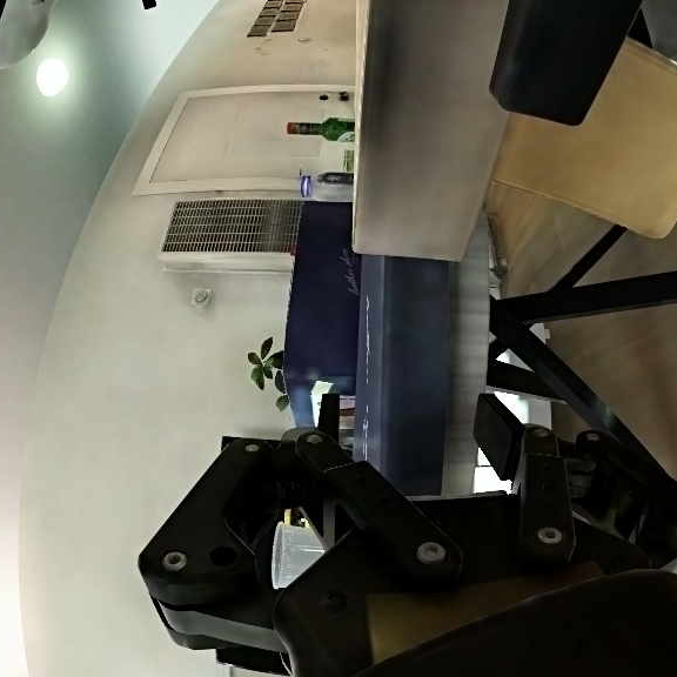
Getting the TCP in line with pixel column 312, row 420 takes 7.1 cm left and 19.9 cm down.
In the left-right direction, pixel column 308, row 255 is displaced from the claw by 6.9 cm left.
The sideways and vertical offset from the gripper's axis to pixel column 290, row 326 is 8.7 cm left and 3.2 cm down.
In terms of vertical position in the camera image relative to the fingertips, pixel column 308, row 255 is further up.
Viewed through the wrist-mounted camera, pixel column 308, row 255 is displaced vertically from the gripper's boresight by 5.1 cm up.
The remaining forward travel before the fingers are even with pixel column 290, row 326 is 31.2 cm.
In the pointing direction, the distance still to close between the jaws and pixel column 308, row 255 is 38.2 cm.
